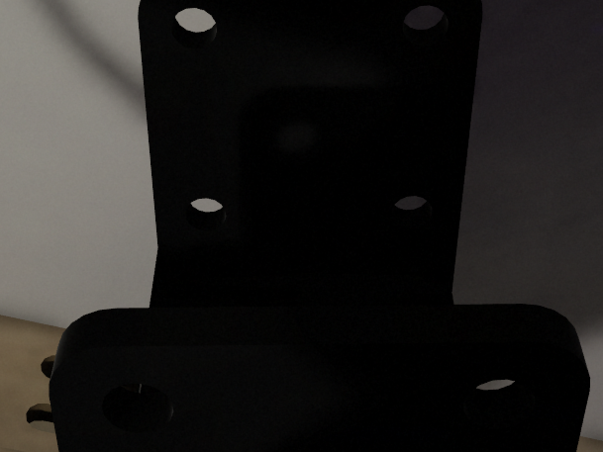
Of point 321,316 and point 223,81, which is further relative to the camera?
point 223,81

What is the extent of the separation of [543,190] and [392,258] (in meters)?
0.134

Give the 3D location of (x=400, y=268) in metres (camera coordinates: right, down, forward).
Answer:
(0.019, 0.008, 0.215)

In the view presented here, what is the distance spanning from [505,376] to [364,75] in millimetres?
85

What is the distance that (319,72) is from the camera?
0.190 m

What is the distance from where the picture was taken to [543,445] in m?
0.122

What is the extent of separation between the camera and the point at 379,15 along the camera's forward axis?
0.602ft

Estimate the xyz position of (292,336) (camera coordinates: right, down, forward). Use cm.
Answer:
(-0.1, 1.1, 11.4)

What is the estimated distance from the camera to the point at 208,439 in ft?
0.399

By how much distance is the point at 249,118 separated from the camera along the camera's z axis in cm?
19.5

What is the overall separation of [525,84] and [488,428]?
20.6 centimetres

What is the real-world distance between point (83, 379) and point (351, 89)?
0.296 feet

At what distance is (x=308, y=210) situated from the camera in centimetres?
20.7

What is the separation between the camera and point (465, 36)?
18.6 cm

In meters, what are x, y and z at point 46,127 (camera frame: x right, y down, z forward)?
(-0.072, -0.028, 0.325)

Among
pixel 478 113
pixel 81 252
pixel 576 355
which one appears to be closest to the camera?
pixel 576 355

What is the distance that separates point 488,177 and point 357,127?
14.4cm

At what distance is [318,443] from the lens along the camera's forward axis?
0.122 m

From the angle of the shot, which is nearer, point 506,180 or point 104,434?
point 104,434

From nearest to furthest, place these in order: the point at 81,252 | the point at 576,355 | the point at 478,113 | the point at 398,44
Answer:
the point at 576,355 < the point at 398,44 < the point at 478,113 < the point at 81,252

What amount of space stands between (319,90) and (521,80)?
5.29 inches

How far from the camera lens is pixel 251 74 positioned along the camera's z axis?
0.623 feet

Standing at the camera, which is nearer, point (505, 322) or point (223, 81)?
point (505, 322)
